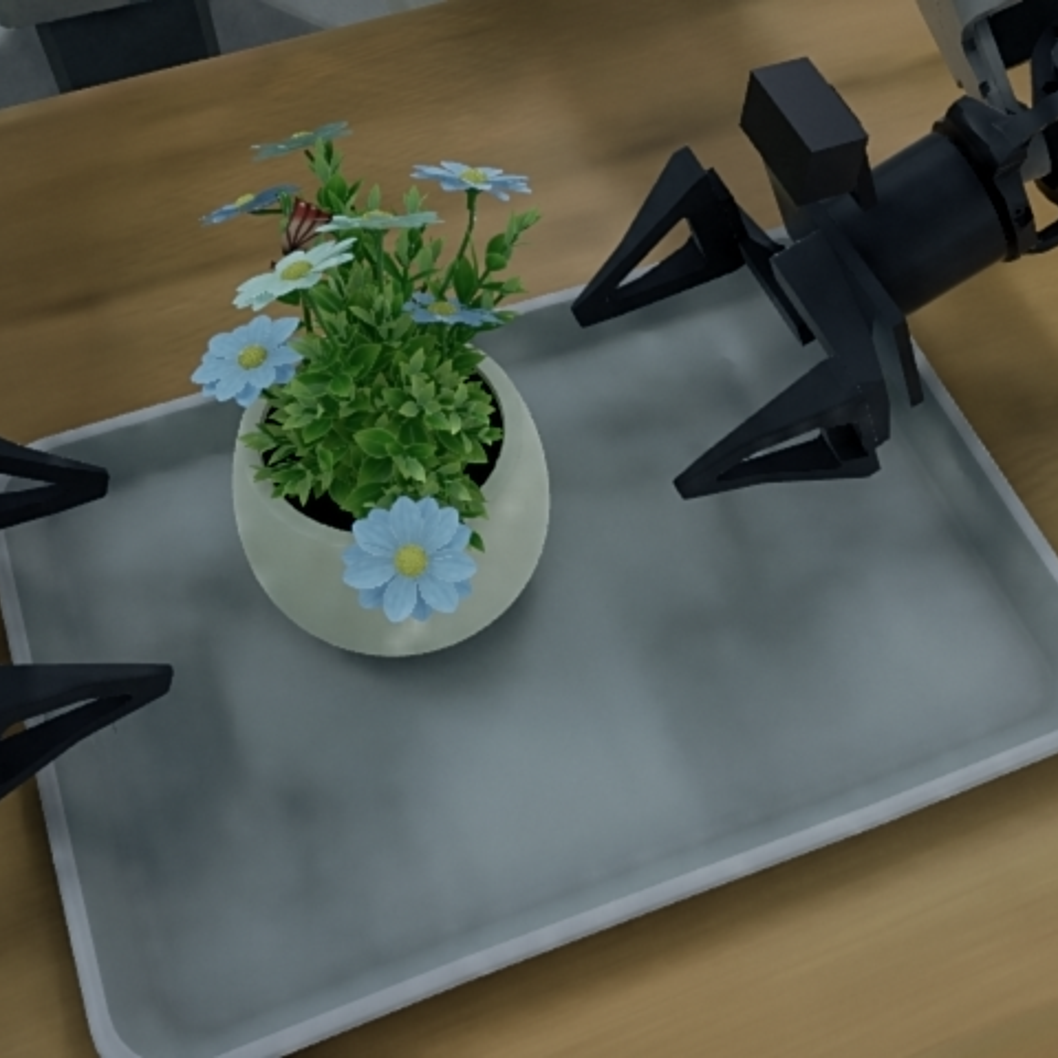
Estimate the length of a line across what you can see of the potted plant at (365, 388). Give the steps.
True size: about 11.2 cm
Edges: (202, 391), (513, 386)
Apparent size = sqrt((513 - 202)^2 + (391 - 386)^2) = 311 px
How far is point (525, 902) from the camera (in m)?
0.51
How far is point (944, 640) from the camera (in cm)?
56.8
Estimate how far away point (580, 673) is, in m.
0.55
